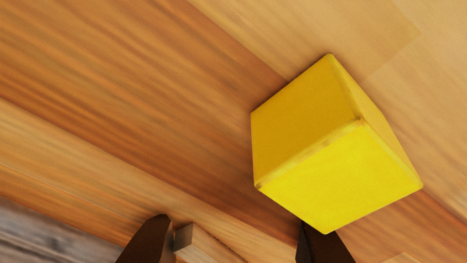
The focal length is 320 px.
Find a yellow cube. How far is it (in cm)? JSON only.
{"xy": [304, 160], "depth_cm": 6.9}
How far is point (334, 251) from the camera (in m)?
0.112
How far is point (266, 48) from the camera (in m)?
0.085
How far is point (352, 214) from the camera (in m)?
0.081
